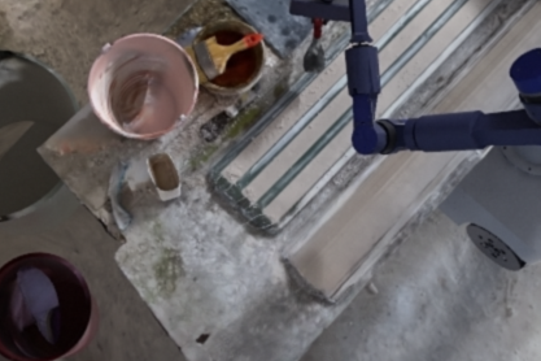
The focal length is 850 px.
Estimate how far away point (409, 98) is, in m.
2.00
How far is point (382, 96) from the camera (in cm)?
199.0
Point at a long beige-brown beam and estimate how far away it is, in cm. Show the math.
Position in the image: (348, 226)
Opposite edges: (347, 181), (401, 231)
Size in the image = √((401 − 347)² + (231 − 181)²) = 74 px
Actual size ≈ 16.2 cm
Distance = focal length × actual size ÷ size in the image = 850 × 16.2 ÷ 74 = 186.1 cm
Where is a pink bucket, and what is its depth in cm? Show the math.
Position in the image: (164, 83)
Opposite edges: (88, 86), (198, 86)
Size in the image = 198 − 88 = 110 px
Actual size ≈ 23.6 cm
Distance = focal length × actual size ÷ size in the image = 850 × 23.6 ÷ 110 = 182.4 cm
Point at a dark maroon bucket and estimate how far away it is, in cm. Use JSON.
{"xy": [21, 325], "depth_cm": 246.8}
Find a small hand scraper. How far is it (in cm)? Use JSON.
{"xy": [310, 57], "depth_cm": 195.9}
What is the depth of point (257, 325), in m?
1.85
